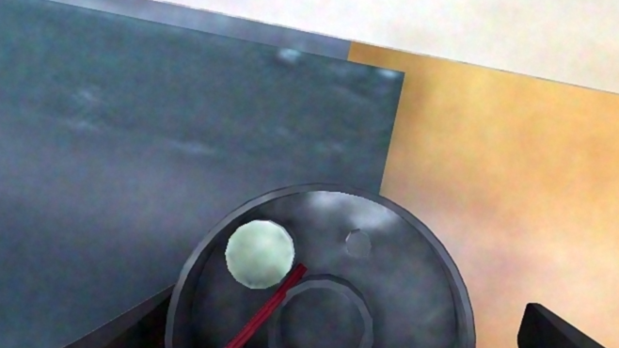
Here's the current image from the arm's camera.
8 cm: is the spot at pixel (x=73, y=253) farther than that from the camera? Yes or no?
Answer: yes
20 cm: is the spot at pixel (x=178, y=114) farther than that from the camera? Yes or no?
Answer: no
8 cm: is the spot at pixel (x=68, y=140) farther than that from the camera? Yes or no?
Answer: yes
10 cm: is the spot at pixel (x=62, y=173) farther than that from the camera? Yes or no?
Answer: yes
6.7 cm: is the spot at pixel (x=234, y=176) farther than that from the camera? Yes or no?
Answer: yes
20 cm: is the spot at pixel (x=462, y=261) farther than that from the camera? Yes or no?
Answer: no
